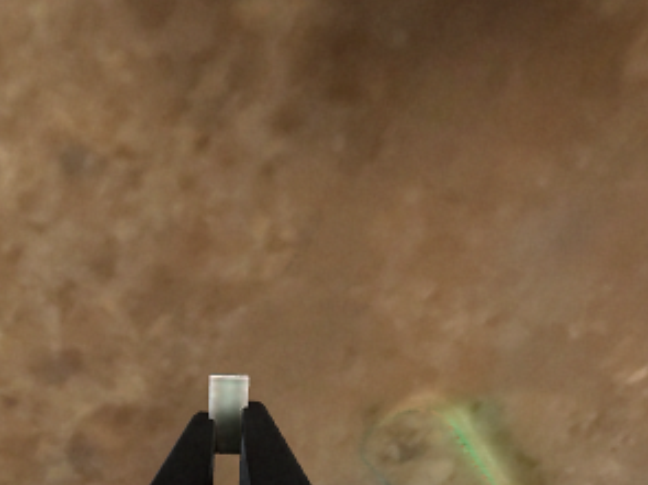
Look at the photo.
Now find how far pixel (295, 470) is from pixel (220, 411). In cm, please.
about 2.4 cm

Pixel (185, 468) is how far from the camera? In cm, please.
about 9.0 cm

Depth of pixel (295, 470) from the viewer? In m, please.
about 0.086 m

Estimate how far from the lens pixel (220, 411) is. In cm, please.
about 10.7 cm

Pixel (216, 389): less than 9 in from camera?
yes

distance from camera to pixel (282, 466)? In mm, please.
about 87 mm

